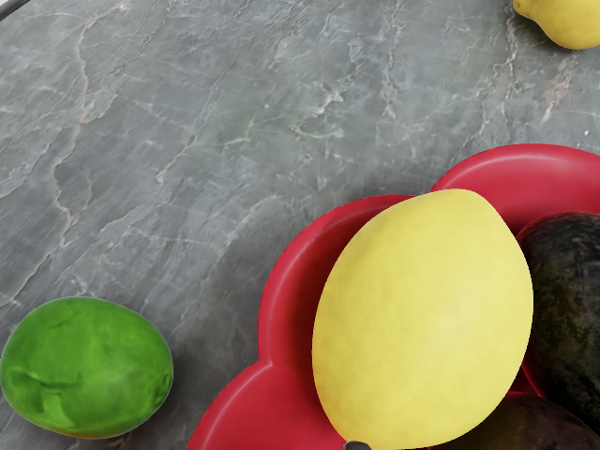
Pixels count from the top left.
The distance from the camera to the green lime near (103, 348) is 0.16 m.
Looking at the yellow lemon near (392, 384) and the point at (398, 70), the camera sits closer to the yellow lemon near (392, 384).
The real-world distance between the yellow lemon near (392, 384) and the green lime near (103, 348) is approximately 0.10 m.
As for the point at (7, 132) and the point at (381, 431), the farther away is the point at (7, 132).
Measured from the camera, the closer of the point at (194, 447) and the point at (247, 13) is the point at (194, 447).
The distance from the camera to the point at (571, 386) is 0.14 m.
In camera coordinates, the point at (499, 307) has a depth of 0.12 m.
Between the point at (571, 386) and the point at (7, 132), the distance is 0.31 m.
